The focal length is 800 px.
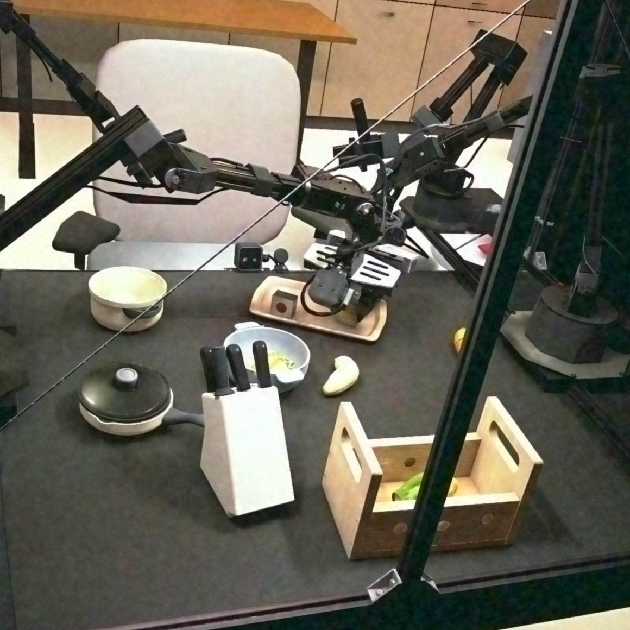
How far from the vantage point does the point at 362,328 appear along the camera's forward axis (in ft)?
4.33

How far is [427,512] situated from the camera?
76.3 cm

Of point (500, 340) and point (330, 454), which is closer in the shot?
point (330, 454)

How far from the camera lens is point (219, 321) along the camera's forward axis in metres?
1.28

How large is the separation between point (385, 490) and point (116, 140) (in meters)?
0.53

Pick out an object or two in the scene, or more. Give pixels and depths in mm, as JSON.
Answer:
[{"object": "banana", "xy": [340, 380], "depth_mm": 1138}, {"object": "glass lid", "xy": [99, 388], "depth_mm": 1008}, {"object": "black knife handle", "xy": [260, 354], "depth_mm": 910}, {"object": "kitchen knife", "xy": [240, 380], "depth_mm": 899}]

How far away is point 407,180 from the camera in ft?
4.16

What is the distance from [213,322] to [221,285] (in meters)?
0.12

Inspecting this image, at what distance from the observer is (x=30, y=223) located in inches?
37.45

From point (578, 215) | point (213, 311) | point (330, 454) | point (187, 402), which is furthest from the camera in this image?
point (578, 215)

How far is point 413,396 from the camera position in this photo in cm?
117.7

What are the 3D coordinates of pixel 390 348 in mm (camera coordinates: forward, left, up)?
(1284, -120, -54)

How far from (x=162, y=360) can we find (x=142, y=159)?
0.33 meters

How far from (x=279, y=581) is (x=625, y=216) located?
3.027ft

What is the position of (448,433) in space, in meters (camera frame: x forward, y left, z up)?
(0.714, -0.119, -0.105)

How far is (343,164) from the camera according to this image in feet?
3.75

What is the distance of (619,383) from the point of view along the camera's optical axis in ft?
4.18

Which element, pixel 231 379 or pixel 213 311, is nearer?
pixel 231 379
